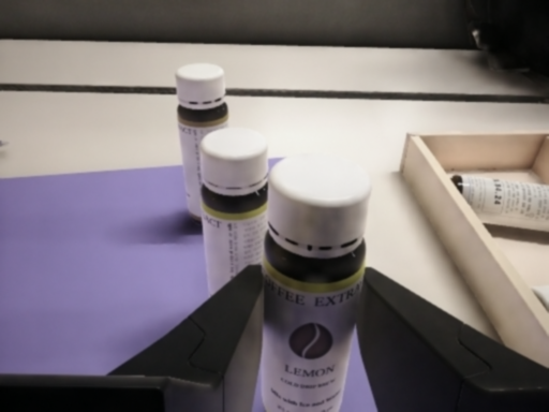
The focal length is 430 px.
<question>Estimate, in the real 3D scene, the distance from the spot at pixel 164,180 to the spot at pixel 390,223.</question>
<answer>13.5 centimetres</answer>
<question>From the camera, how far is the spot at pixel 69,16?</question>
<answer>52.2 centimetres</answer>
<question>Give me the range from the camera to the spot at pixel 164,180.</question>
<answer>26.2 centimetres</answer>
